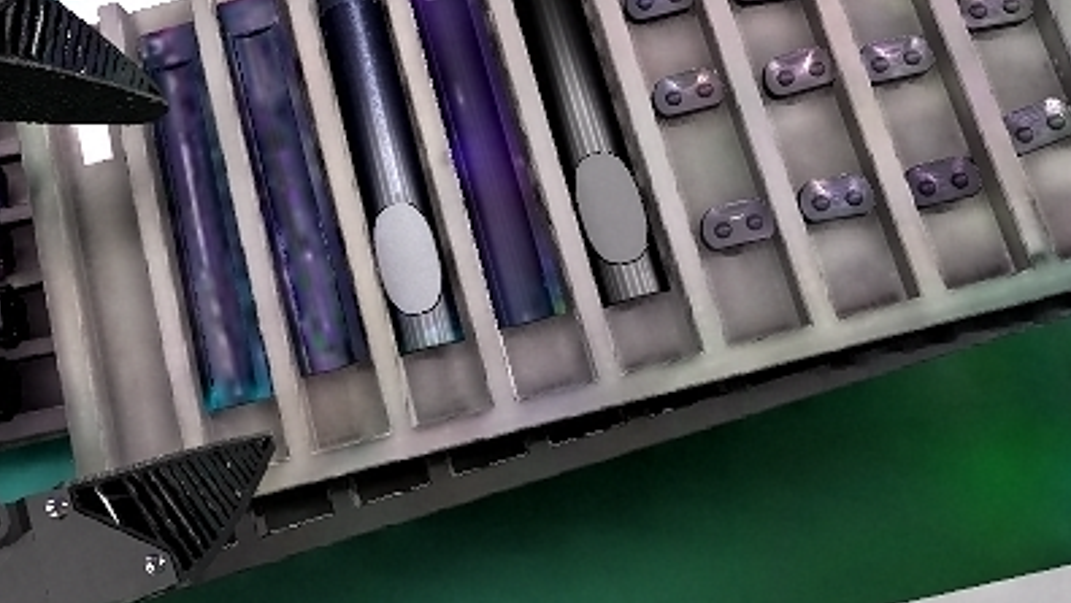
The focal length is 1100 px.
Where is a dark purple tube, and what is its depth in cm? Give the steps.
Location: (325, 333)
Edge pixels: (257, 190), (321, 174)
Apparent span = √((321 − 257)² + (190 − 174)²) = 66 px
Actual span ≈ 2.2 cm
Distance = focal length × actual span / apparent span = 1100 × 2.2 / 66 = 36.7 cm
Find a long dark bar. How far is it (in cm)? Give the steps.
Location: (490, 174)
Edge pixels: (449, 142), (513, 124)
Apparent span = √((513 − 449)² + (142 − 124)²) = 66 px
Actual span ≈ 2.1 cm
Distance = focal length × actual span / apparent span = 1100 × 2.1 / 66 = 35.0 cm
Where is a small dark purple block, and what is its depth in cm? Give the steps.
Location: (942, 179)
Edge pixels: (912, 189), (978, 173)
Apparent span = √((978 − 912)² + (189 − 173)²) = 68 px
Actual span ≈ 2.0 cm
Distance = focal length × actual span / apparent span = 1100 × 2.0 / 68 = 32.4 cm
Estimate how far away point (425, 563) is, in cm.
52.1
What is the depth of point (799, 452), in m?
0.51
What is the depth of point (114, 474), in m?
0.23
